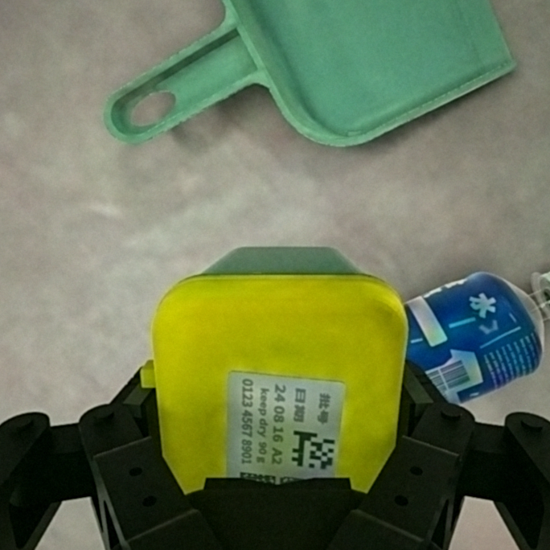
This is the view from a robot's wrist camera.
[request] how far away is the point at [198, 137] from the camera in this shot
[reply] Looks like 27 cm.
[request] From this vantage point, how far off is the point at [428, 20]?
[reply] Roughly 24 cm.
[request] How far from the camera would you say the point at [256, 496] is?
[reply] Somewhere near 9 cm.
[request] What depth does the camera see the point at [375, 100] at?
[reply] The depth is 26 cm.
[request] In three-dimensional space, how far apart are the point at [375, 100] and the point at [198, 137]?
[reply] Roughly 10 cm in a straight line.
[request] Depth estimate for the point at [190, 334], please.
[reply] Close to 12 cm.
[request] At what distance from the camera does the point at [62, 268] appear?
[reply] Around 30 cm.
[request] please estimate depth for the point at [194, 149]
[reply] 27 cm or so.
